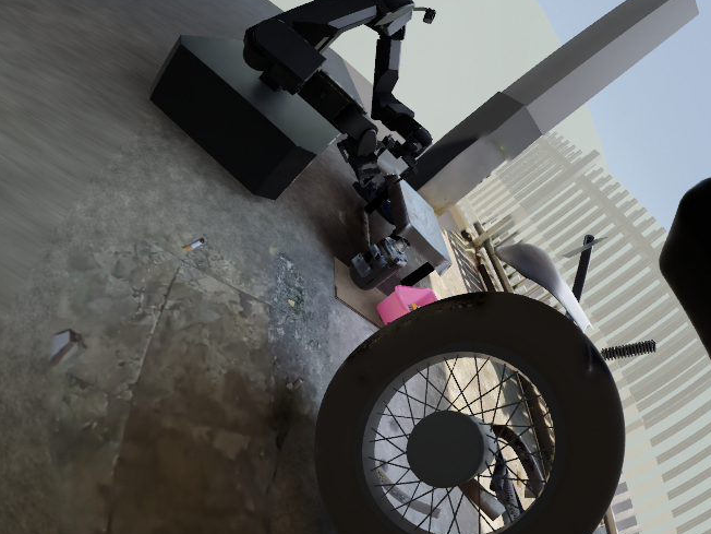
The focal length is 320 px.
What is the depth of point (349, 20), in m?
0.61
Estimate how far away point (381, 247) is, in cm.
103.9
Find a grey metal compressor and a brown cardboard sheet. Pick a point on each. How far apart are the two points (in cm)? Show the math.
Grey metal compressor: pixel (378, 267), depth ≈ 104.8 cm
Brown cardboard sheet: pixel (364, 308), depth ≈ 107.0 cm
Gap in the image plane ≈ 14.5 cm
Depth gap = 107.0 − 104.8 = 2.2 cm
Distance = √(gap in the image plane² + depth gap²) = √(14.5² + 2.2²) = 14.7 cm
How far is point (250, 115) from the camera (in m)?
0.78
